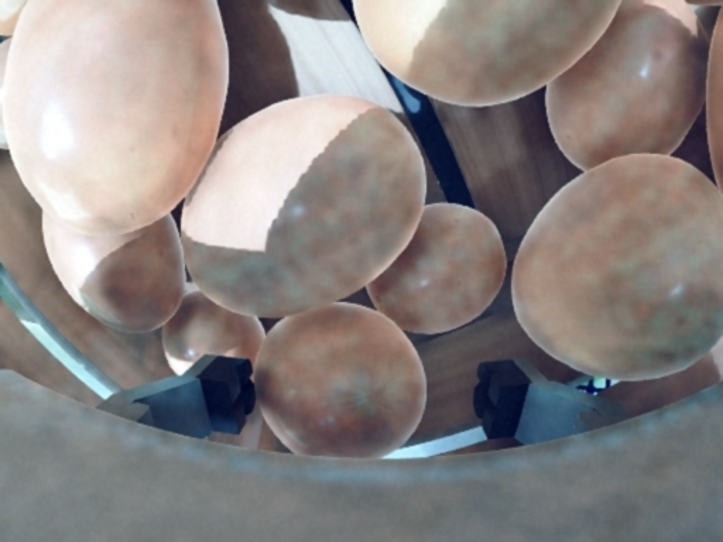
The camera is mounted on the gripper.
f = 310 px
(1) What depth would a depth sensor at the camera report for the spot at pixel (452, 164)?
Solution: 13.5cm
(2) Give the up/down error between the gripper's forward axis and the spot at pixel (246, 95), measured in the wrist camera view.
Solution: Up: 9.1cm
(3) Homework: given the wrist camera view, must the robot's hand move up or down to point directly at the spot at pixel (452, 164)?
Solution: Up
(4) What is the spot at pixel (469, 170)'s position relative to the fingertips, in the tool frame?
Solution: Right: 3.8cm; up: 6.6cm; forward: 2.9cm
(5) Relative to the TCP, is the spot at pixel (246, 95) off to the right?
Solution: No
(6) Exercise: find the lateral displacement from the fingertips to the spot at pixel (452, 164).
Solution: Right: 3.9cm
